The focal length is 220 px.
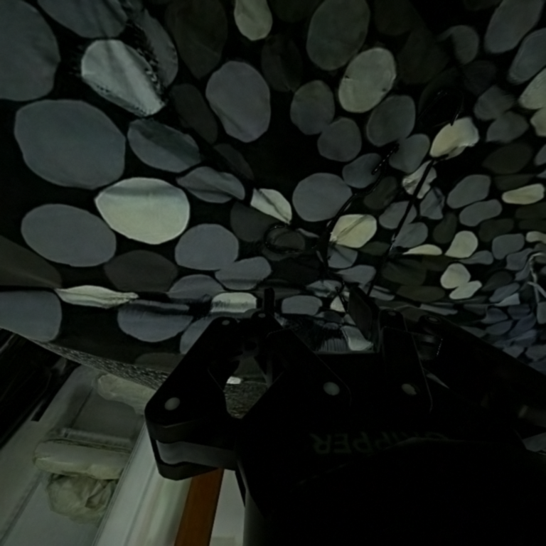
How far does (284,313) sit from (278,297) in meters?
0.05

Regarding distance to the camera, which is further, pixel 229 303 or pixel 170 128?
pixel 229 303

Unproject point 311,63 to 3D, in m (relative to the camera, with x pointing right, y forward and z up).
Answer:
(0.041, 0.236, 0.221)

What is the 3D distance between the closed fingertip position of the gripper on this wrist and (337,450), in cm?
11.6

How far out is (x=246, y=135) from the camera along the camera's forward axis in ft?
0.98

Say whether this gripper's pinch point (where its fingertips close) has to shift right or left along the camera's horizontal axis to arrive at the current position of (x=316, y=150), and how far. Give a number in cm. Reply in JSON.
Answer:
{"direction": "right", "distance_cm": 2.9}

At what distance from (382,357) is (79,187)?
0.34 m

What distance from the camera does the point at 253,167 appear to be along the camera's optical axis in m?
0.32

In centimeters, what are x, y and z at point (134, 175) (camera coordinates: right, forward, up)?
(-17.3, 28.0, 12.2)

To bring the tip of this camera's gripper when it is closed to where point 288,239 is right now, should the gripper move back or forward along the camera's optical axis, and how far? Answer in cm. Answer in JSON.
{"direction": "forward", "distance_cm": 23.1}

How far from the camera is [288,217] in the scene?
0.37 m

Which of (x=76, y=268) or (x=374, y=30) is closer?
(x=374, y=30)

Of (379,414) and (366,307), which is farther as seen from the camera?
(366,307)

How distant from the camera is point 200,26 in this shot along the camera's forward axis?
24.6 cm

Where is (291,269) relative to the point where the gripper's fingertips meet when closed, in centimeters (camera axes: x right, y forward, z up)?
(0.8, 27.1, 2.5)

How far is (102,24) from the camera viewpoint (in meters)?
0.25

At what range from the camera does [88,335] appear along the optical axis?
37.2 cm

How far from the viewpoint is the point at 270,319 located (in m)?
0.12

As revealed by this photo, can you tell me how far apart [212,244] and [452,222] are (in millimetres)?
394

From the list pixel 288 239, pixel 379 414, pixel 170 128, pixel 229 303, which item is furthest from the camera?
pixel 229 303

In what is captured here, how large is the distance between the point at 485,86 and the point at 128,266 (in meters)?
0.48

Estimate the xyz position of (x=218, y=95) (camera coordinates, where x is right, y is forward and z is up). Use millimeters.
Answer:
(-66, 271, 215)

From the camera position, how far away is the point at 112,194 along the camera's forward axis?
27.2 centimetres

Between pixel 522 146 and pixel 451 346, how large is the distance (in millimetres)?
318

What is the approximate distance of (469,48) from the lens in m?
0.21

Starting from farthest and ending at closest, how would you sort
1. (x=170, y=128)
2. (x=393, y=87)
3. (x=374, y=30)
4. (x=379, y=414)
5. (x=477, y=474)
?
(x=170, y=128) > (x=393, y=87) > (x=374, y=30) > (x=379, y=414) > (x=477, y=474)

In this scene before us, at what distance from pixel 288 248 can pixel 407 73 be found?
267mm
